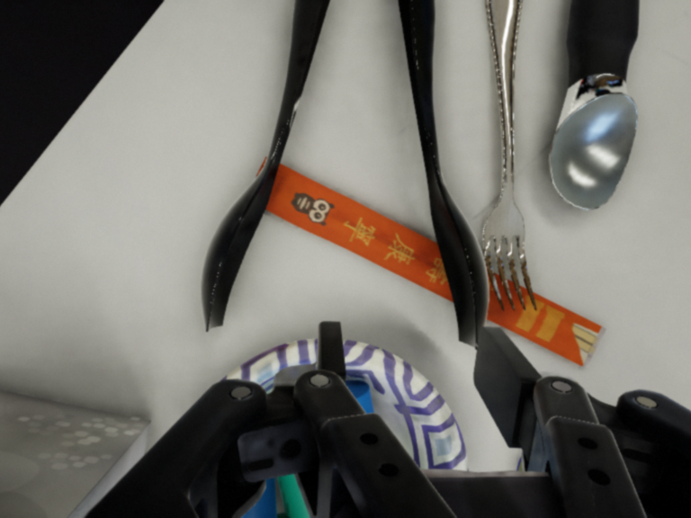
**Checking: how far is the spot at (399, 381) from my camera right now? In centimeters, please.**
Roughly 25.5 cm from the viewpoint.

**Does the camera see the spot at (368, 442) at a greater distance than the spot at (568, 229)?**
No.

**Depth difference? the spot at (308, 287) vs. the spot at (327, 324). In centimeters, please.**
My estimate is 13.0 cm.

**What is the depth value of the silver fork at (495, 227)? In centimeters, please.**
The silver fork at (495, 227) sits about 29.2 cm away.

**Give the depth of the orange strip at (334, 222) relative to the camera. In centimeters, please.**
Roughly 28.3 cm.

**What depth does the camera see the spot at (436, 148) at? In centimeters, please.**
I'd estimate 25.9 cm.

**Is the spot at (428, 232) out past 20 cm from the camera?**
Yes.

